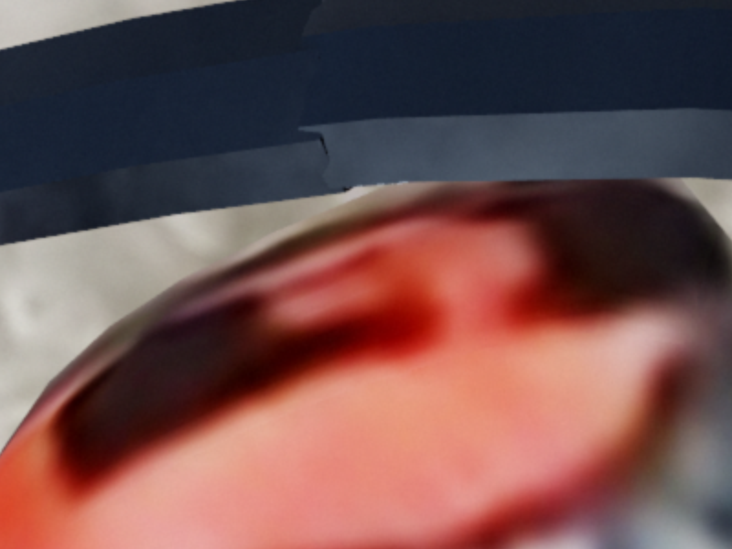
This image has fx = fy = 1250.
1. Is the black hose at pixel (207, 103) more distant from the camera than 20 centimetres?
No.
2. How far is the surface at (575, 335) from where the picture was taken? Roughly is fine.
About 8 centimetres.
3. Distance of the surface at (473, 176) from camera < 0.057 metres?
No.
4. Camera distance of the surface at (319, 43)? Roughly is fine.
About 8 centimetres.
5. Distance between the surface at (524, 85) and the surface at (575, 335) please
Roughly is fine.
About 2 centimetres.
